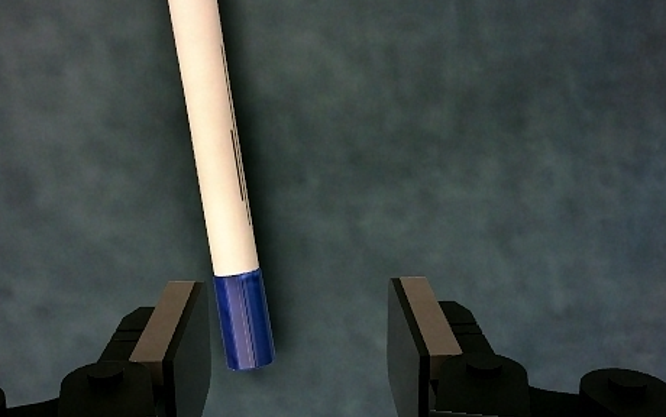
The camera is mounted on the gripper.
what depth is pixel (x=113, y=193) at I'd say 10.3 inches.
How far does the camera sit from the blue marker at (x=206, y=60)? Approximately 9.6 inches.
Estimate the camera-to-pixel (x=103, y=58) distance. It's roughly 10.2 inches from the lens.
